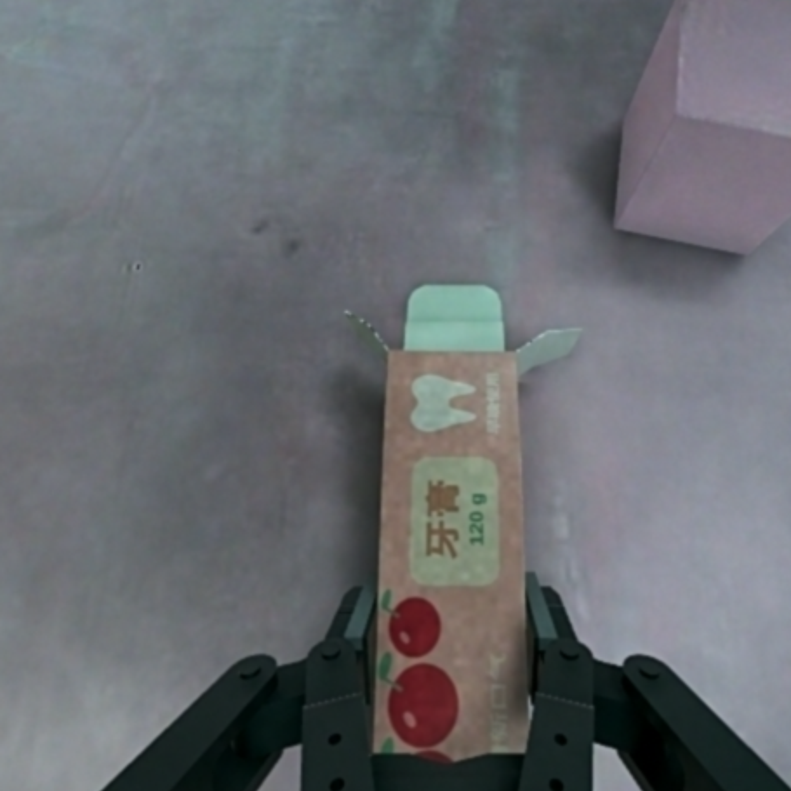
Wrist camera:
Based on this wrist cam shot, is the pink cube block left of where the TCP is now? (Y/N) -> N
how far do the fingers have to go forward to get to the pink cube block
Tell me briefly. -> Still 1.6 inches.
